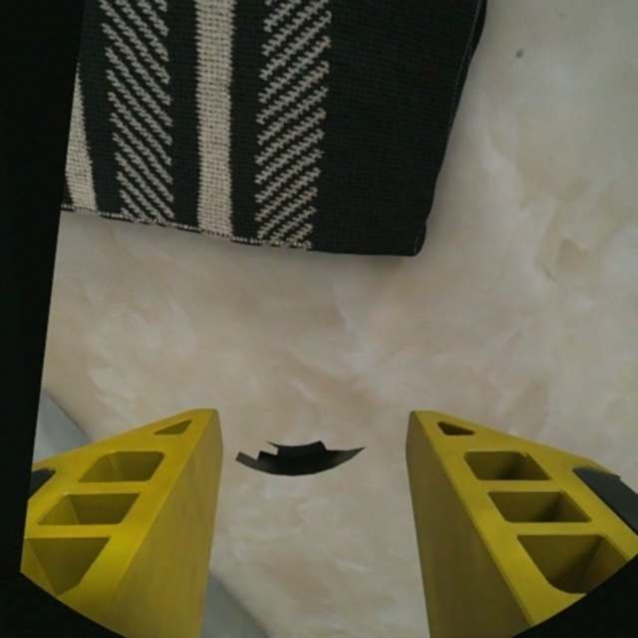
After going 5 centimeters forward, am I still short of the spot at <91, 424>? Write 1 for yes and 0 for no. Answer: 1
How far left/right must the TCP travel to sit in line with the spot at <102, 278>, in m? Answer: 0.082 meters to the left
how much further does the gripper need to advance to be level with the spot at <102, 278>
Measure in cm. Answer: around 9.1 centimeters
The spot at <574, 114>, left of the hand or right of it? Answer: right
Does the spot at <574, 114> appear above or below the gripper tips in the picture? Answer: above
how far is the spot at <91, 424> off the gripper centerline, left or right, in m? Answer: 0.106 meters to the left
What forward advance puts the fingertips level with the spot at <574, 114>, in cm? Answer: around 6.8 centimeters
